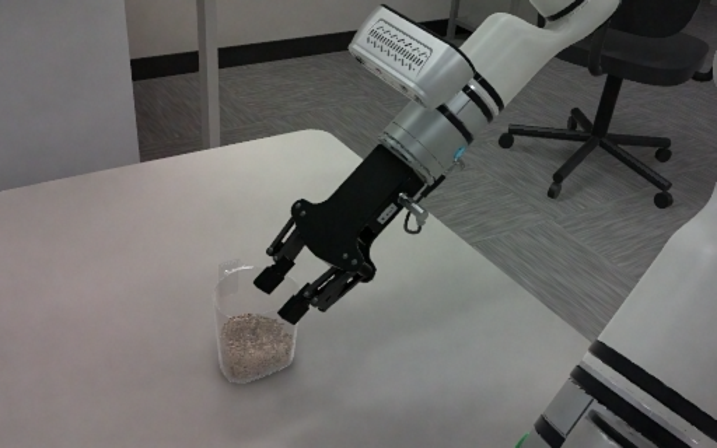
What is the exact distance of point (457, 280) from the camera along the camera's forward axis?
2.394 ft

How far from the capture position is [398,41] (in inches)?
18.56

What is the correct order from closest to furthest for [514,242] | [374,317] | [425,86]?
1. [425,86]
2. [374,317]
3. [514,242]

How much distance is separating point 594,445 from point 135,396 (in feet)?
1.536

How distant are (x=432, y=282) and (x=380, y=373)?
0.143 metres

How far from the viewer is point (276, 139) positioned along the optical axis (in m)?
0.960

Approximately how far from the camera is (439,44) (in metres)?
0.451

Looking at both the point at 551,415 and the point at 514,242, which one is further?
the point at 514,242

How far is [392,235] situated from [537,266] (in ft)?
4.419

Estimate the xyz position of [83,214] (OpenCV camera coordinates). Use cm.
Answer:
(-29.8, -1.0, 77.4)

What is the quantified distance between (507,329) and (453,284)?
0.078m

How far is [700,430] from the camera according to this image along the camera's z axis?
0.755ft

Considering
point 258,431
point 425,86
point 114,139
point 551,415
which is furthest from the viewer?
point 114,139

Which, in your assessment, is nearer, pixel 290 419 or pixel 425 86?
pixel 425 86

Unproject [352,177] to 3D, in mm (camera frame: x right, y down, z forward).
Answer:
(-5, -37, 558)

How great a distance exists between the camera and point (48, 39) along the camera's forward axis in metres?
0.794

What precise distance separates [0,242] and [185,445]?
33.3 cm

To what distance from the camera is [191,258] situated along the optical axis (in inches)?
28.53

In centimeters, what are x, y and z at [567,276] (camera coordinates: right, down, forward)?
(59.1, 14.8, 201.7)

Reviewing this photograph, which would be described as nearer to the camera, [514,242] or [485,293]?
[485,293]

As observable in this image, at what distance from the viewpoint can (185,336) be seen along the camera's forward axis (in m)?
0.629

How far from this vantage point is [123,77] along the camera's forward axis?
88.5cm

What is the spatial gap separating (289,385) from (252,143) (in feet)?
1.427
